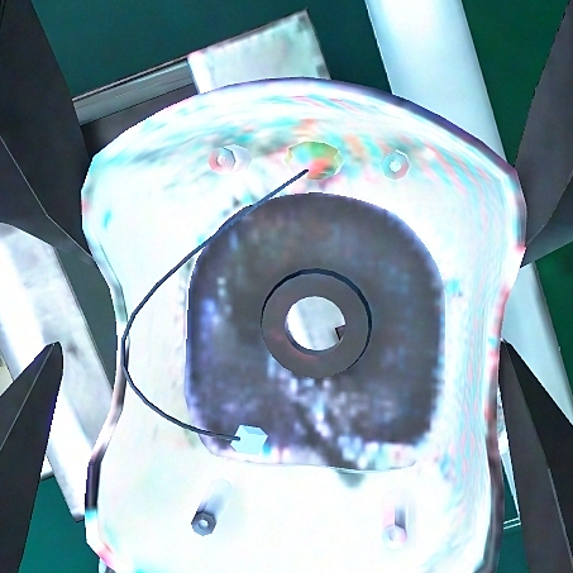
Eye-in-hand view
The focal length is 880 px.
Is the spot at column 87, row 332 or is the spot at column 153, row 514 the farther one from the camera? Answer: When the spot at column 87, row 332 and the spot at column 153, row 514 are compared by camera distance, the farther is the spot at column 87, row 332.
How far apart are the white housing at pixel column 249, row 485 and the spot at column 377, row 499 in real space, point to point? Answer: The 3D distance between the white housing at pixel column 249, row 485 and the spot at column 377, row 499 comes to 2.5 cm.
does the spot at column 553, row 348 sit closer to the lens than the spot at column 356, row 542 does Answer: no
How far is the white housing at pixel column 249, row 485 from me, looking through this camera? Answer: In this image, the depth of the white housing at pixel column 249, row 485 is roughly 17.2 cm.
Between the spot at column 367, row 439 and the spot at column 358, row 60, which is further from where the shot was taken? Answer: Depth comparison of the spot at column 358, row 60 and the spot at column 367, row 439: the farther is the spot at column 358, row 60.
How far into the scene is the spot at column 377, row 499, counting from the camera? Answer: From the look of it, the spot at column 377, row 499 is 16.7 cm from the camera.
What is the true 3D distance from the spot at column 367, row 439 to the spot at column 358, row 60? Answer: The spot at column 367, row 439 and the spot at column 358, row 60 are 27.6 cm apart.
